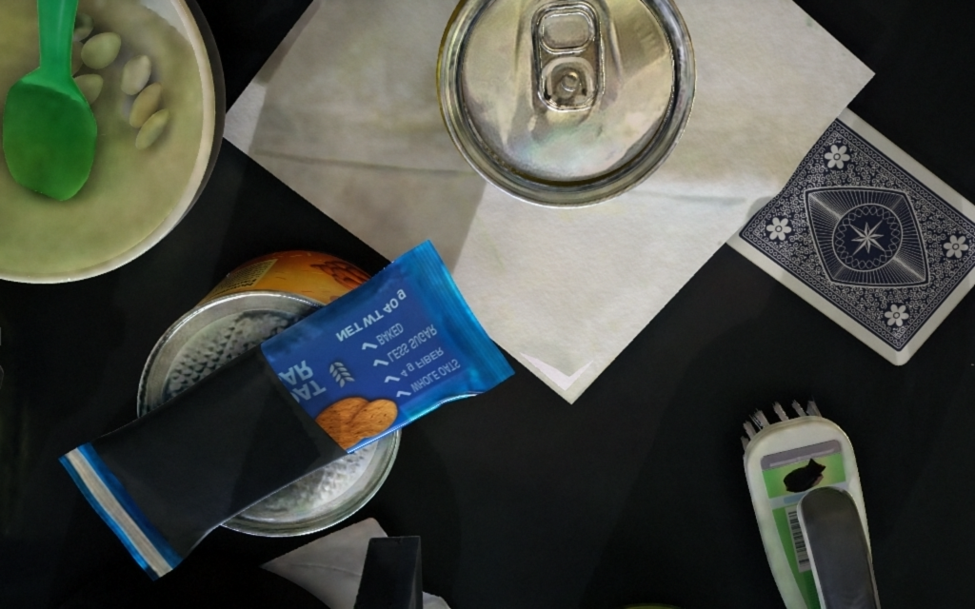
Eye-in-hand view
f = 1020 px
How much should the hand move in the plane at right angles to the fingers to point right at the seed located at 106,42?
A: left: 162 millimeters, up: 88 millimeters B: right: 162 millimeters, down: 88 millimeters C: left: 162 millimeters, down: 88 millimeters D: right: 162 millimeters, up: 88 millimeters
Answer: A
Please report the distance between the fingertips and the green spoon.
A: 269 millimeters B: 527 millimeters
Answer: A
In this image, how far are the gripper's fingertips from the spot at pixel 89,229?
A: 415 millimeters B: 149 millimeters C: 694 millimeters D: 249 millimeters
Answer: D
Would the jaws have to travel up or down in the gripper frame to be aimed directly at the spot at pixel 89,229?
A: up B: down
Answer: A
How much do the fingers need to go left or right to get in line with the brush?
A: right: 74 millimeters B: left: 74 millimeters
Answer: A
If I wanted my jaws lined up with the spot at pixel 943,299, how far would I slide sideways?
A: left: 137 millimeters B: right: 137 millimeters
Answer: B
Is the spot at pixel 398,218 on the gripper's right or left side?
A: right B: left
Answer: B
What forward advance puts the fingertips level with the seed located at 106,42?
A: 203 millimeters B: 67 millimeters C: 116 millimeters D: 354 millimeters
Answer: A
